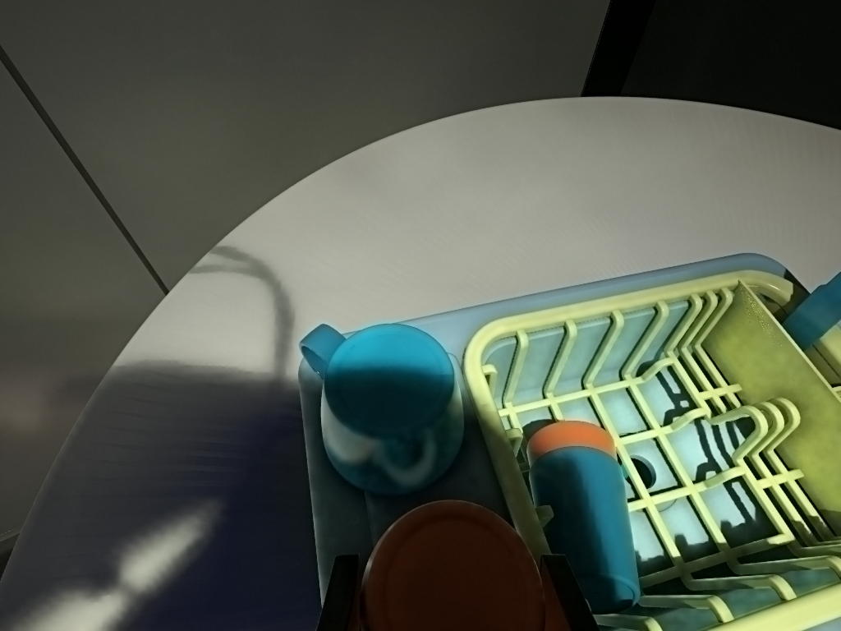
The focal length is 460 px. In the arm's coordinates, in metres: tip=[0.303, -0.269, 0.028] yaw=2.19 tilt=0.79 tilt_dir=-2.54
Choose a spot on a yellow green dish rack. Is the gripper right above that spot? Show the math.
Yellow green dish rack: at (779, 396)
Going straight down, the gripper lands at: (445, 579)
Error right in the image: about 0.168 m
Error up in the image: about 0.079 m
Image right, in the arm's axes = (cos(yaw), sin(yaw)) = (cos(2.19), sin(2.19)) = (-0.580, 0.814)
Image up, in the arm's axes = (-sin(yaw), cos(yaw)) = (-0.814, -0.580)
Move = error right * image right + error up * image up = 0.168 * (-0.580, 0.814) + 0.079 * (-0.814, -0.580) = (-0.162, 0.091) m
New position = tip + move = (0.303, -0.269) + (-0.162, 0.091) = (0.141, -0.178) m
Distance to move = sqrt((-0.162)^2 + 0.091^2) = 0.186 m
Lined up (within 0.02 m)? 0.186 >= 0.02, so no
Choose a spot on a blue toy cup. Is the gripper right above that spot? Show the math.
Blue toy cup: at (405, 419)
Going straight down, the gripper lands at: (445, 579)
Error right in the image: about -0.014 m
Error up in the image: about 0.042 m
Image right, in the arm's axes = (cos(yaw), sin(yaw)) = (cos(2.19), sin(2.19)) = (-0.580, 0.814)
Image up, in the arm's axes = (-sin(yaw), cos(yaw)) = (-0.814, -0.580)
Move = error right * image right + error up * image up = -0.014 * (-0.580, 0.814) + 0.042 * (-0.814, -0.580) = (-0.026, -0.036) m
New position = tip + move = (0.303, -0.269) + (-0.026, -0.036) = (0.277, -0.305) m
Distance to move = sqrt((-0.026)^2 + (-0.036)^2) = 0.044 m
Lined up (within 0.02 m)? 0.044 >= 0.02, so no
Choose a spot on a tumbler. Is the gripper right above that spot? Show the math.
Tumbler: at (553, 434)
Going straight down, the gripper lands at: (445, 579)
Error right in the image: about 0.054 m
Error up in the image: about 0.060 m
Image right, in the arm's axes = (cos(yaw), sin(yaw)) = (cos(2.19), sin(2.19)) = (-0.580, 0.814)
Image up, in the arm's axes = (-sin(yaw), cos(yaw)) = (-0.814, -0.580)
Move = error right * image right + error up * image up = 0.054 * (-0.580, 0.814) + 0.060 * (-0.814, -0.580) = (-0.080, 0.009) m
New position = tip + move = (0.303, -0.269) + (-0.080, 0.009) = (0.223, -0.260) m
Distance to move = sqrt((-0.080)^2 + 0.009^2) = 0.081 m
Lined up (within 0.02 m)? 0.081 >= 0.02, so no
